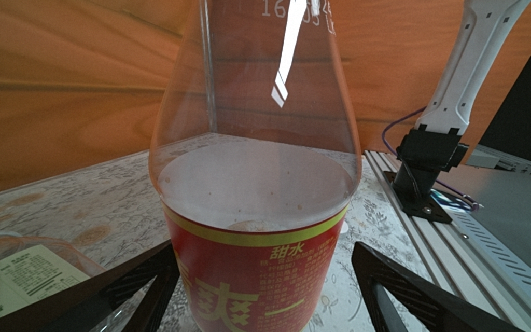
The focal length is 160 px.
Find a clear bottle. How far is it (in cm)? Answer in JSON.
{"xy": [247, 151], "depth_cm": 3.0}
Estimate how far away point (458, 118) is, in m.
0.26
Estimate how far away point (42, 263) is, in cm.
12.7
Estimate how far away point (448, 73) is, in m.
0.25
